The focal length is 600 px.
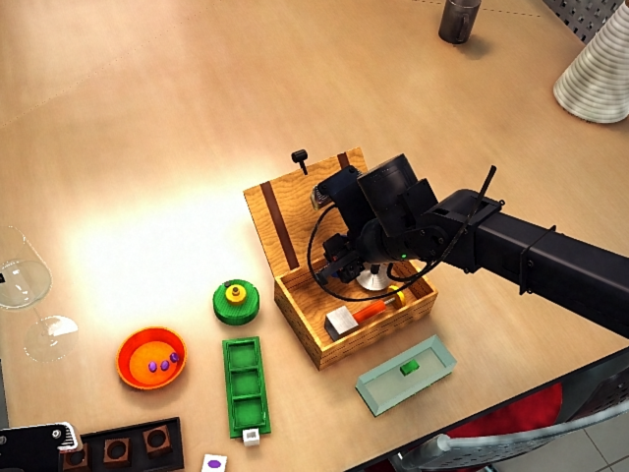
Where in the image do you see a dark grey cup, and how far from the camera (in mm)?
[451,23], 1350 mm

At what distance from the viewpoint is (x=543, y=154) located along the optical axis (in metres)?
1.176

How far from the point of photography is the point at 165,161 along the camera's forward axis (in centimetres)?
109.5

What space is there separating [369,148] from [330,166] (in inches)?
10.36

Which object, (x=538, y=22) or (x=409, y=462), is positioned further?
(x=538, y=22)

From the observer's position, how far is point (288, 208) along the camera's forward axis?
885mm

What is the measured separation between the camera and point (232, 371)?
840 millimetres

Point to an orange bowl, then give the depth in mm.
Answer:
(132, 368), 840 mm

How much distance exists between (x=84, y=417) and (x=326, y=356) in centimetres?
33.4

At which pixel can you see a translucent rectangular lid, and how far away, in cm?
(383,380), 82.0 cm

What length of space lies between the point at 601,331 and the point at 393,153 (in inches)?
18.81

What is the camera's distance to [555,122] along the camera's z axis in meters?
1.240

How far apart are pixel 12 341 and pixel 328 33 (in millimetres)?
931

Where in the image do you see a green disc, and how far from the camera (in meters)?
(243, 298), 0.882 meters

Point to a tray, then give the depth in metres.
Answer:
[239, 386], 0.835 metres

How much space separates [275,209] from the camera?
87.7 cm

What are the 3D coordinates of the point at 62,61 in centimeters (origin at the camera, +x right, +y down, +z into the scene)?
(-52.7, -36.4, 125.2)

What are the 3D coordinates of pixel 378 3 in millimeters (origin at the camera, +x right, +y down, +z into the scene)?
(158, -571, 1473)

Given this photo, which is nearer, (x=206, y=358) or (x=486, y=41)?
(x=206, y=358)

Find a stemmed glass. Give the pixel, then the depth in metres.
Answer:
(52,340), 0.850 metres

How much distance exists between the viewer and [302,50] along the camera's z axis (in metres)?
1.332

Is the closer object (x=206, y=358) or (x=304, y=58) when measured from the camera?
(x=206, y=358)

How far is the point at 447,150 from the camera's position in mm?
1164
